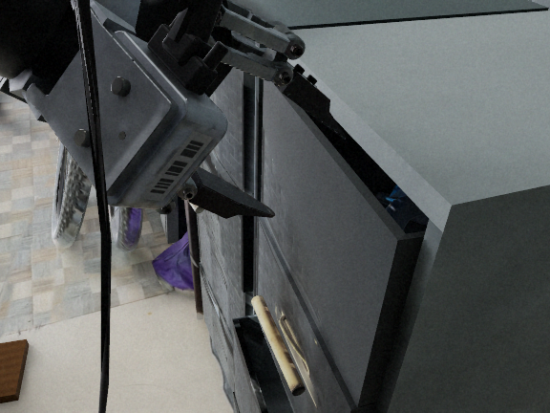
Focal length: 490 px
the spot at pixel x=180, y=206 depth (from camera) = 1.36 m
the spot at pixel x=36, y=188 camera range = 1.61 m
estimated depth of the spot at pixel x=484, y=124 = 0.35 m
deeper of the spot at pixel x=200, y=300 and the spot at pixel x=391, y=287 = The spot at pixel x=200, y=300
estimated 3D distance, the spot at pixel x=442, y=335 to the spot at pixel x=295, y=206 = 0.18 m
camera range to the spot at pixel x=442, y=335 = 0.35 m
